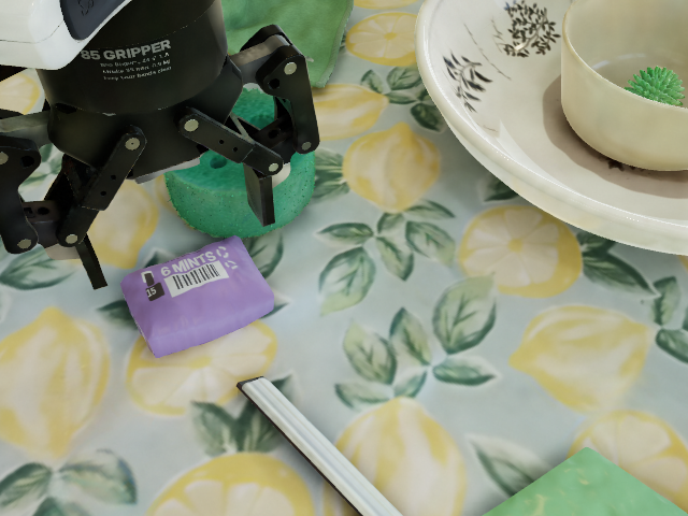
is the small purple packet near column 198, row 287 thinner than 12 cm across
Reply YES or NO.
YES
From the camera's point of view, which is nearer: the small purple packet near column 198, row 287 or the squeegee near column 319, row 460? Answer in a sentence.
Of the squeegee near column 319, row 460 and the small purple packet near column 198, row 287, the one nearer the lens is the squeegee.
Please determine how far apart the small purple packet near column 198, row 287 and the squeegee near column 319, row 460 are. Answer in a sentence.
Measured in 3D, the distance from the small purple packet near column 198, row 287 to the squeegee near column 319, row 460 is 12.2 cm.
